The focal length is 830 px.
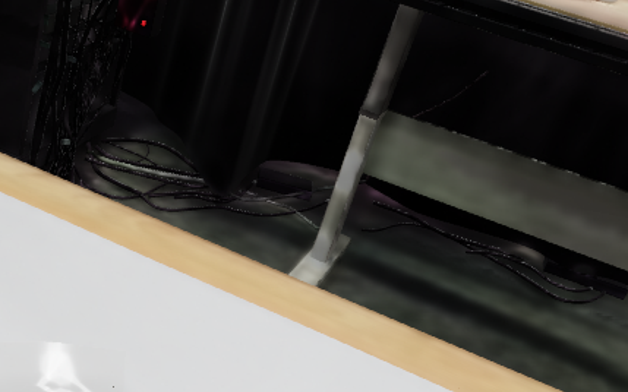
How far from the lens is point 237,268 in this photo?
0.512m

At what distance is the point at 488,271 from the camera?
83.05 inches

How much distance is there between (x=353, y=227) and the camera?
82.79 inches

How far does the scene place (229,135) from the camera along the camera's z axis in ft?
6.286

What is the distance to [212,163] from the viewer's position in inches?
77.38

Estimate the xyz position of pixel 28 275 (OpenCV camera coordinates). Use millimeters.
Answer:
(-142, 40, 400)

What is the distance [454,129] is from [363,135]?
0.462 metres

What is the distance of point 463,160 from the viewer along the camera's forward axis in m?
1.733

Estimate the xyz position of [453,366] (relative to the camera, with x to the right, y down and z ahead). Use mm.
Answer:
(76, 96, 490)

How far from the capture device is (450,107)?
2.094 meters

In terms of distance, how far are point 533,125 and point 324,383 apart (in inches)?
70.40

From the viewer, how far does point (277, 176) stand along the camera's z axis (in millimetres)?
2168

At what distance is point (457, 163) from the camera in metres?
1.739

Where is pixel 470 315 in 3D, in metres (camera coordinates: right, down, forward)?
(0.328, 0.257, 1.887)
